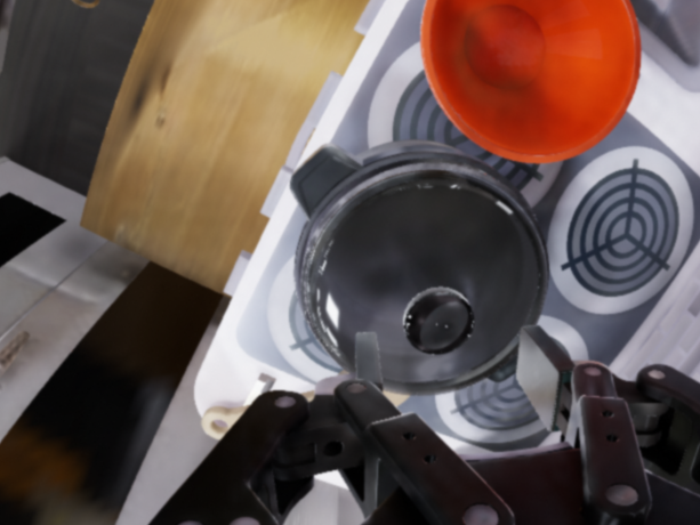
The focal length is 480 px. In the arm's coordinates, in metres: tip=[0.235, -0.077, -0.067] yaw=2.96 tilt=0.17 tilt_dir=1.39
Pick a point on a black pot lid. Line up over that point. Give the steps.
Black pot lid: pixel (417, 267)
Spot straight below the gripper: (435, 315)
Offset right in the image ≈ -0.007 m
Offset up in the image ≈ 0.015 m
Image right, in the arm's axes = (cos(yaw), sin(yaw)) = (cos(2.96), sin(2.96)) = (-0.984, 0.181)
Image up, in the arm's axes = (-sin(yaw), cos(yaw)) = (-0.181, -0.984)
Move = offset right · image right + offset up · image up = -0.007 · (-0.984, 0.181) + 0.015 · (-0.181, -0.984) = (0.004, -0.016) m
New position = tip + move = (0.235, -0.077) + (0.004, -0.016) = (0.239, -0.093) m
Length of the move = √(0.004² + (-0.016)²) = 0.016 m
Lined up already (within 0.02 m)? 0.016 < 0.02, so yes
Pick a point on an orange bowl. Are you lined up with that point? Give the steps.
Orange bowl: pixel (524, 11)
Spot straight below the gripper: (435, 315)
Offset right in the image ≈ 0.064 m
Offset up in the image ≈ 0.129 m
Image right, in the arm's axes = (cos(yaw), sin(yaw)) = (cos(2.96), sin(2.96)) = (-0.984, 0.181)
Image up, in the arm's axes = (-sin(yaw), cos(yaw)) = (-0.181, -0.984)
Move = offset right · image right + offset up · image up = 0.064 · (-0.984, 0.181) + 0.129 · (-0.181, -0.984) = (-0.086, -0.115) m
New position = tip + move = (0.235, -0.077) + (-0.086, -0.115) = (0.149, -0.192) m
Length of the move = √((-0.086)² + (-0.115)²) = 0.144 m
Lined up (within 0.02 m)? 0.144 ≥ 0.02, so no
